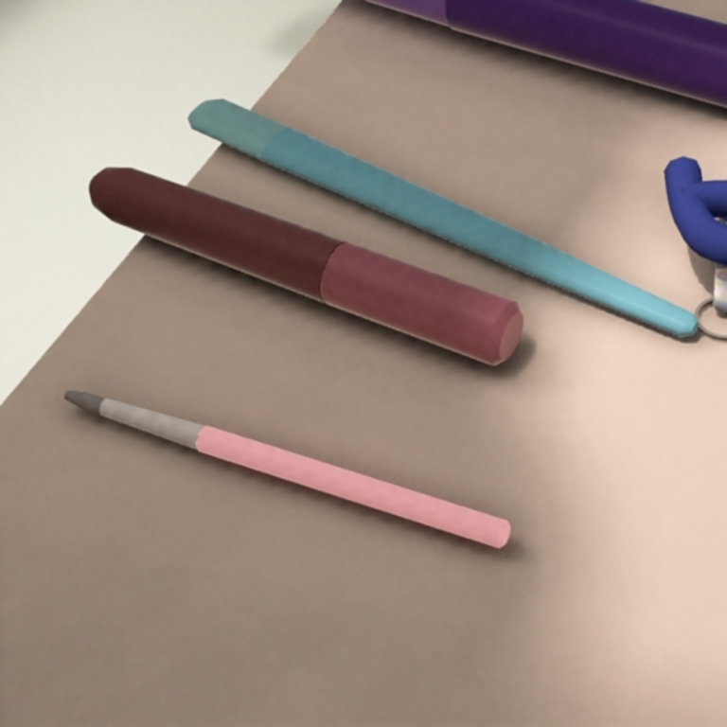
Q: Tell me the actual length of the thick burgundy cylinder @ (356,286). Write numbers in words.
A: forty-four millimetres
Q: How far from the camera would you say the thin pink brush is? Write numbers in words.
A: three hundred sixty-seven millimetres
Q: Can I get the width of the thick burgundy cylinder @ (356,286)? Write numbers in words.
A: fourteen millimetres
